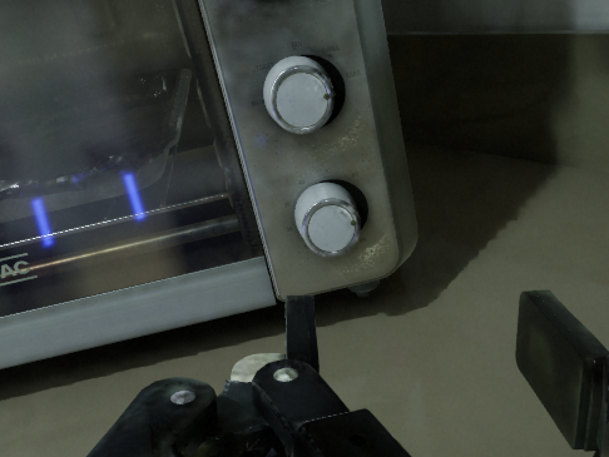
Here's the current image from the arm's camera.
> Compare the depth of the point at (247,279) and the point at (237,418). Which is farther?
point at (247,279)
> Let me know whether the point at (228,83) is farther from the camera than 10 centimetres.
yes
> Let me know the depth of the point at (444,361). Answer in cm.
33.2
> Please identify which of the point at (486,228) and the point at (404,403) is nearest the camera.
point at (404,403)
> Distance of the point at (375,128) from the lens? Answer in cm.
32.7
